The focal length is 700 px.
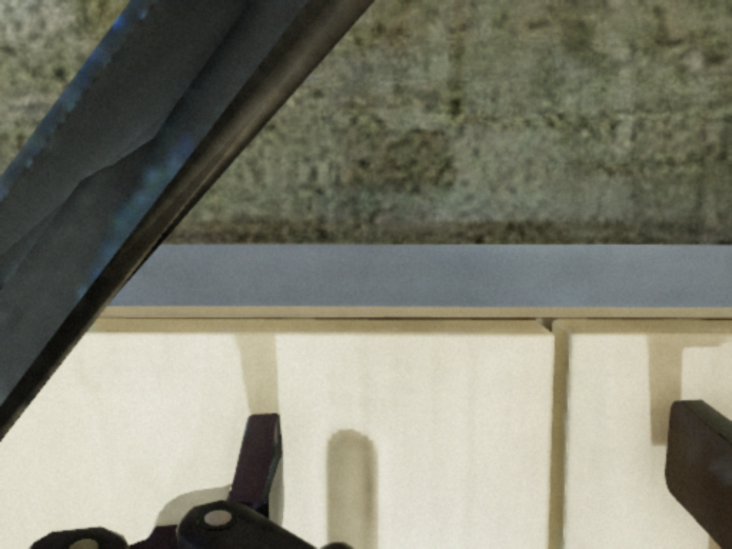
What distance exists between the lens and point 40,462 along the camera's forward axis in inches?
6.65

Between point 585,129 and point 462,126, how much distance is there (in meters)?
0.079

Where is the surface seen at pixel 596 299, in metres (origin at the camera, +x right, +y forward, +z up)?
(0.151, 0.459, -0.016)

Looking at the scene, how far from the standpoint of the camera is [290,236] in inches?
18.04

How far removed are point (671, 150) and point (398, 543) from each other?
36.7 cm

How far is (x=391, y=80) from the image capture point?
447 millimetres

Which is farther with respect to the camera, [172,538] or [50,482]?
[50,482]

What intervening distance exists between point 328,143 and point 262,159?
0.143 feet

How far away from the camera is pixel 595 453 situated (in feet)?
0.546

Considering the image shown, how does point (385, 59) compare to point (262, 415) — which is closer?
point (262, 415)

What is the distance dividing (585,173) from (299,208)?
0.186 m

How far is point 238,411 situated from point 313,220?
0.976ft

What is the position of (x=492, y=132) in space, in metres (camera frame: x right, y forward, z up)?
(0.081, 0.450, 0.091)

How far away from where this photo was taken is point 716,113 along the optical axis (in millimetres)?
447

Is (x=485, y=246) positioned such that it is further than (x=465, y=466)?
Yes

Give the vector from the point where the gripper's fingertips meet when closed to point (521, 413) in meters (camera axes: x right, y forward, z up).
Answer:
(0.012, -0.001, 0.003)

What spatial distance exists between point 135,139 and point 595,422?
0.157 meters

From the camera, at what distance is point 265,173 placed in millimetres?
454

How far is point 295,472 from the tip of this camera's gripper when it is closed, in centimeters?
4.3

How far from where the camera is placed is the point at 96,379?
0.547 feet

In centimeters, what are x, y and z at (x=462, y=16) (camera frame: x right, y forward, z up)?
(6.1, 44.2, 16.2)

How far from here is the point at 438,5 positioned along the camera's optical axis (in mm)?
441

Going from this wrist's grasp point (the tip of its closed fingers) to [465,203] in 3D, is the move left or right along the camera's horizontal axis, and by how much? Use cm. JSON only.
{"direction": "right", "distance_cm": 4.0}

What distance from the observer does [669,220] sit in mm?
455

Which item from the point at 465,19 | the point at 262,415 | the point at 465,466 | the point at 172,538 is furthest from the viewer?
the point at 465,19

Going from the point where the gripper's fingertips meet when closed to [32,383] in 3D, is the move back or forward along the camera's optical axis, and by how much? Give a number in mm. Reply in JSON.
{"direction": "back", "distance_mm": 138}

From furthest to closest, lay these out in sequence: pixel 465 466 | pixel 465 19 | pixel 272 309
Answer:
pixel 465 19 → pixel 272 309 → pixel 465 466
